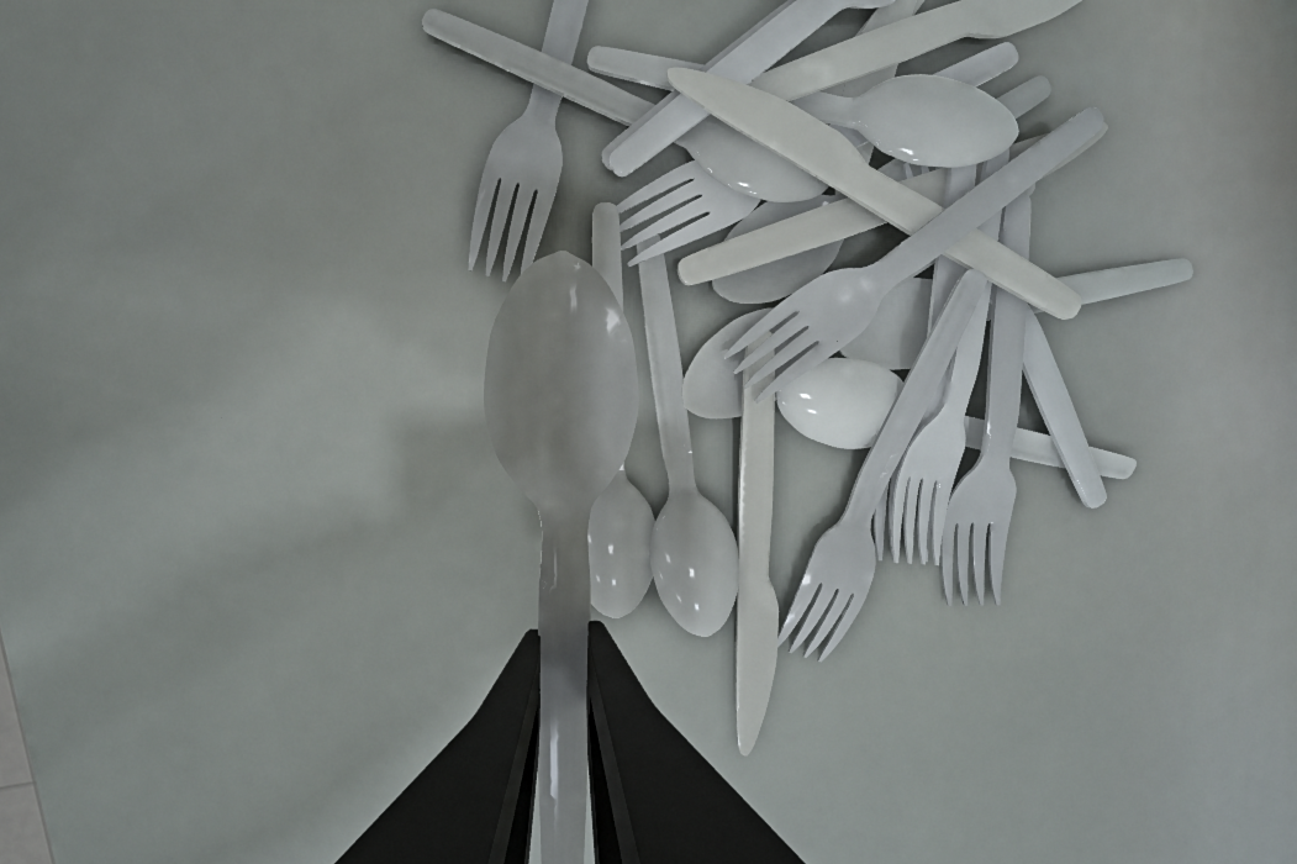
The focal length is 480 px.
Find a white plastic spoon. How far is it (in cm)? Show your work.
Pixel: (919, 120)
Edge pixels: (898, 158), (909, 75)
Size in the image = √((909 - 898)² + (158 - 75)²) = 84 px
Real size ≈ 2.9 cm
Depth = focal length · real size / size in the image = 480 · 2.9 / 84 = 16.6 cm
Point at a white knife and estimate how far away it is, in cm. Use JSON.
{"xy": [750, 635], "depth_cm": 18.2}
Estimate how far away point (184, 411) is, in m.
0.170
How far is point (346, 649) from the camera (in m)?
0.179
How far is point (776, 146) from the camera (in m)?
0.159
